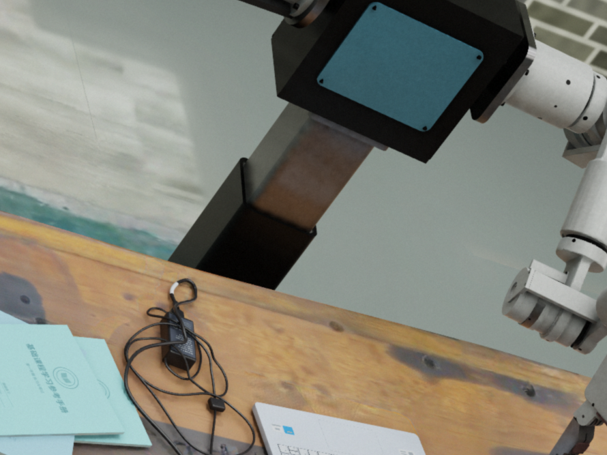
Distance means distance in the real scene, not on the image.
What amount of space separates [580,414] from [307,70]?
0.680 m

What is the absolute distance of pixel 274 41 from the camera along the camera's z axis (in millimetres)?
3994

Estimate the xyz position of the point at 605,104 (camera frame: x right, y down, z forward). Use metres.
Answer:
(0.490, -0.200, 4.007)

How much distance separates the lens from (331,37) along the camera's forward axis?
3824mm

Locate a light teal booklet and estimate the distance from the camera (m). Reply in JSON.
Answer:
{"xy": [56, 384], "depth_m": 3.554}

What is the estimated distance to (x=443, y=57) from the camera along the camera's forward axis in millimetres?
3858

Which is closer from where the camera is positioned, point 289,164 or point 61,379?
point 61,379

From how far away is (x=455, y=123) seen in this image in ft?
12.943

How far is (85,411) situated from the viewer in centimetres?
354.4

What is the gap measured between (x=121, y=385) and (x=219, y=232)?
504 millimetres

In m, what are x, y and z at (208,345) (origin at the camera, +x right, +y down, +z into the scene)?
(-0.146, 0.182, 3.799)

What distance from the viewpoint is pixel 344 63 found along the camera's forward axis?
12.638 feet

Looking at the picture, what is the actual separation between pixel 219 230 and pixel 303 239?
0.463 feet

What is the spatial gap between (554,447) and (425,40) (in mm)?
664

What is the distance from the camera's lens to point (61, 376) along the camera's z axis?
3.572 meters

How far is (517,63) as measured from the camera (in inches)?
153.21

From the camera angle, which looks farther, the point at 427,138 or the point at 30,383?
the point at 427,138

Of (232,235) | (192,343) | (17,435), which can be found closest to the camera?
(17,435)
